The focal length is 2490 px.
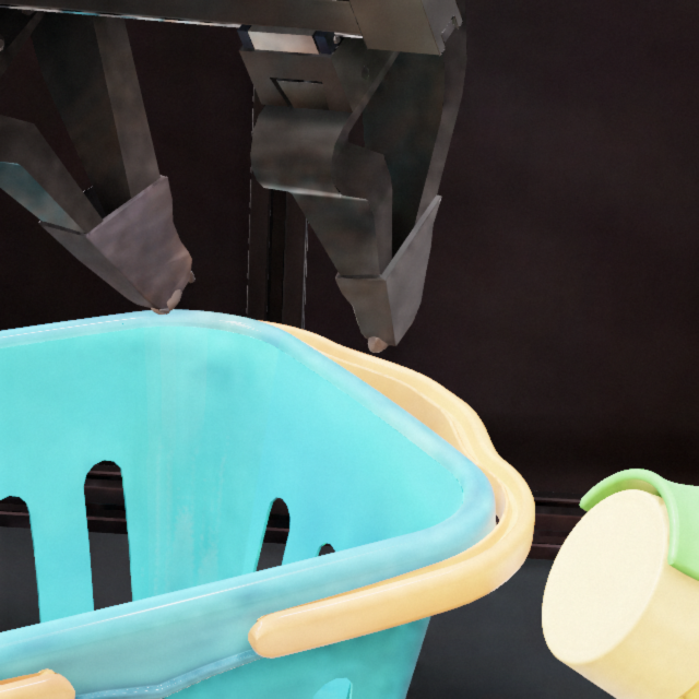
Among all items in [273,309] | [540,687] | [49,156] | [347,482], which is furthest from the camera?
[273,309]

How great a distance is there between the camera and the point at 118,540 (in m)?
0.920

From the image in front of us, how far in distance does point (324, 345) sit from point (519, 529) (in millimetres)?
134

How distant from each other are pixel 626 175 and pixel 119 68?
0.393 m

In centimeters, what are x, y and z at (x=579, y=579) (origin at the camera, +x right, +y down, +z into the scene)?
(3.1, 3.1, 33.4)

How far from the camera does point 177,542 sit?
0.795m

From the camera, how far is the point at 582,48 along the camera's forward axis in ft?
2.860

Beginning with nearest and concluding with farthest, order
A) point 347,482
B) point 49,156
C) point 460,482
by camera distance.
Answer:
point 49,156 → point 460,482 → point 347,482

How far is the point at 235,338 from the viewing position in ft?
2.556

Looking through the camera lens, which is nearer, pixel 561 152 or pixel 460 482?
pixel 460 482

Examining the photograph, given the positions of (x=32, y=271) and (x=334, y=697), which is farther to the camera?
(x=32, y=271)

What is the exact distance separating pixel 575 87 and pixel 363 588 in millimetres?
296

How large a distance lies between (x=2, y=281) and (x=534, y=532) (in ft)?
0.711

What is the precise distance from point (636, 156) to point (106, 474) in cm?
22.8

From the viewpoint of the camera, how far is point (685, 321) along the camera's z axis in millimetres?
910

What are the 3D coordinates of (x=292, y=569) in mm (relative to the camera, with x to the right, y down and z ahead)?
(-14, 55, 627)

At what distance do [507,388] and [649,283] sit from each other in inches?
2.59

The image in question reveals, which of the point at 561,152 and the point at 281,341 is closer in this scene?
the point at 281,341

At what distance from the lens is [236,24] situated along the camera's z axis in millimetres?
451

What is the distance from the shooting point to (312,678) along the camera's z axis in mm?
659

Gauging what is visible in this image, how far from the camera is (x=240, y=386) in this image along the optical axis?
781 mm

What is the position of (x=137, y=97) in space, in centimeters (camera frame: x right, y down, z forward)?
(-4.5, -5.3, 53.0)

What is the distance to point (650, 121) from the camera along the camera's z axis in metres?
0.881
